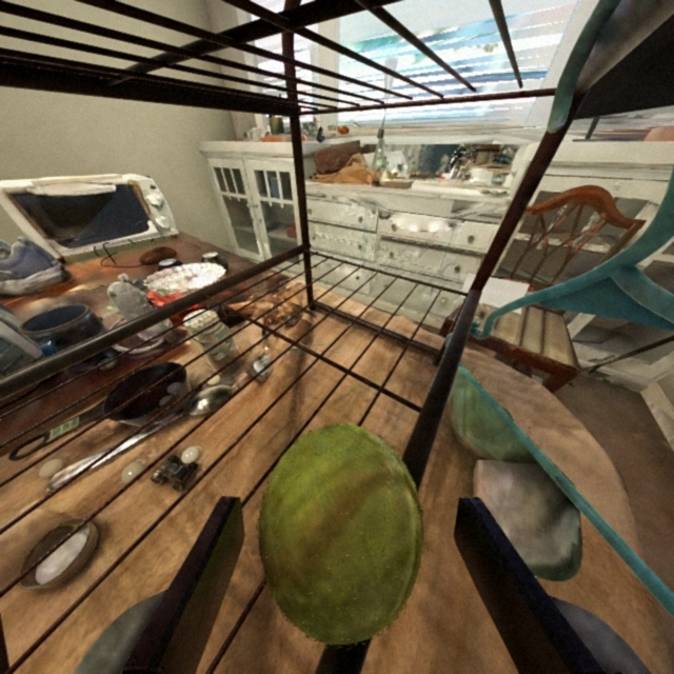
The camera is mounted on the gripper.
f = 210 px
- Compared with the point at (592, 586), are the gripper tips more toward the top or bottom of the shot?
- Top.
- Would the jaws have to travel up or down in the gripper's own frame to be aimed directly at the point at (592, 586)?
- Down.
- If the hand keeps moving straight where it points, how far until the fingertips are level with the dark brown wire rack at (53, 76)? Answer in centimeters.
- 8.9 cm.
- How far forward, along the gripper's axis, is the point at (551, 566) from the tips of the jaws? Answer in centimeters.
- 1.7 cm.
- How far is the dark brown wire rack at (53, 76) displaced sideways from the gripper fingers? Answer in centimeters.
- Left by 18.4 cm.
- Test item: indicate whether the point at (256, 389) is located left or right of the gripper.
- Left.
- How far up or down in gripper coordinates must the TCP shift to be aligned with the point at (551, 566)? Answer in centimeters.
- Down by 8.0 cm.
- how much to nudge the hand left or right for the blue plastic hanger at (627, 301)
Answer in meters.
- Right by 0.110 m.
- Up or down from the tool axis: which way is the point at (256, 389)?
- Down.
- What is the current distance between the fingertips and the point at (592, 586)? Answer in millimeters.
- 276 mm.
